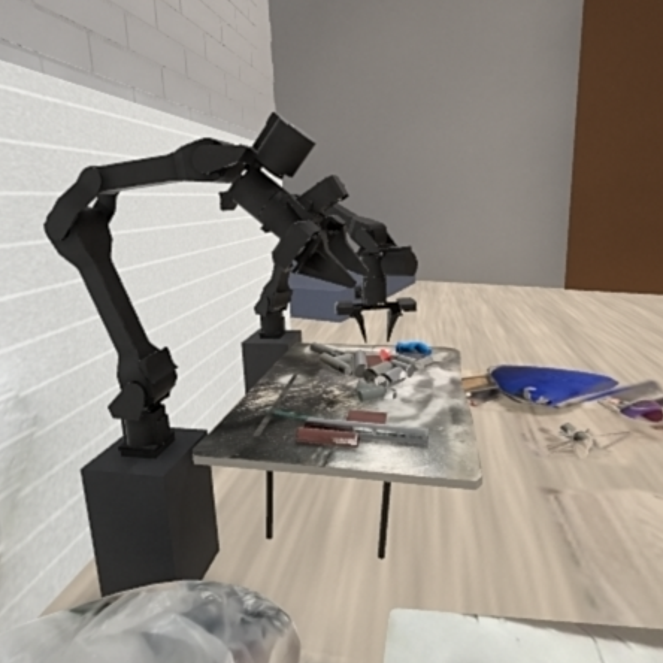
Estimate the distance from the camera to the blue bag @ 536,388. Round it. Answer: Approximately 133 cm
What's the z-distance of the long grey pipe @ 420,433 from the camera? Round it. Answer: Approximately 73 cm
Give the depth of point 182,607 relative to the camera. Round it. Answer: Approximately 66 cm
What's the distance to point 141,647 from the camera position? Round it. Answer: Approximately 60 cm
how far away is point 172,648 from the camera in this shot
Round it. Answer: Approximately 59 cm
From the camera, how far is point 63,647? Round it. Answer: Approximately 61 cm
